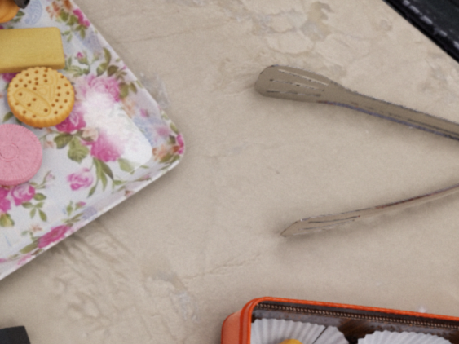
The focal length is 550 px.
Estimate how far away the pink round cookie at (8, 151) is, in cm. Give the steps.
Real size ≈ 4.6 cm
Edges: (8, 123), (8, 185)
Size in the image = 185 - 123 = 62 px
Distance from the camera = focal length · real size / size in the image = 550 · 4.6 / 62 = 40.8 cm
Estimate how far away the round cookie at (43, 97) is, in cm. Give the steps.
Real size ≈ 4.7 cm
Edges: (7, 97), (74, 97)
Size in the image = 74 - 7 = 67 px
Distance from the camera = focal length · real size / size in the image = 550 · 4.7 / 67 = 38.6 cm
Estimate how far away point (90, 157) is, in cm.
41.3
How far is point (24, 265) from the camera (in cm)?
37.8
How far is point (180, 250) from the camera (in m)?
0.40
